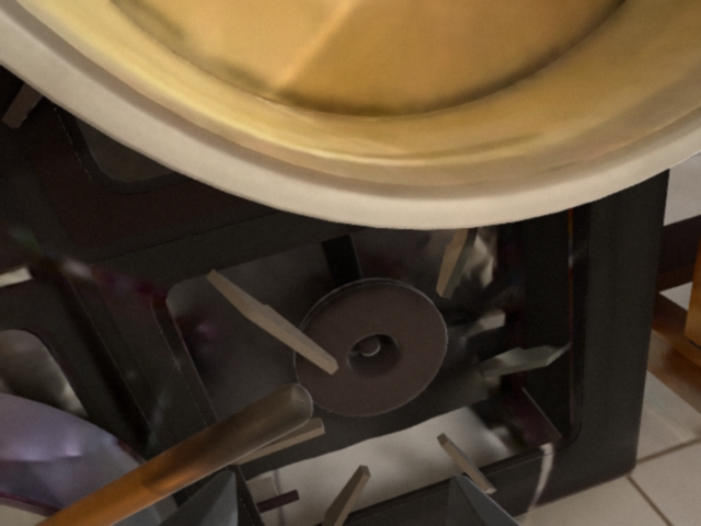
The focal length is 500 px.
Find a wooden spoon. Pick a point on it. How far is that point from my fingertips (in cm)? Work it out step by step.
Where the fingertips would meet: pixel (342, 497), depth ≈ 10.7 cm
Wooden spoon: pixel (150, 486), depth ≈ 19.3 cm
Forward = object depth - fingertip depth = 19.3 - 10.7 = 8.6 cm
Right of the fingertips ≈ -7.5 cm
Down from the fingertips ≈ 3.6 cm
Straight-line distance = sqrt(forward^2 + right^2 + down^2) = sqrt(8.6^2 + (-7.5)^2 + 3.6^2) = 12.0 cm
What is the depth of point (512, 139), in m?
0.173
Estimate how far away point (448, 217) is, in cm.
14.0
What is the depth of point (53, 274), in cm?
26.3
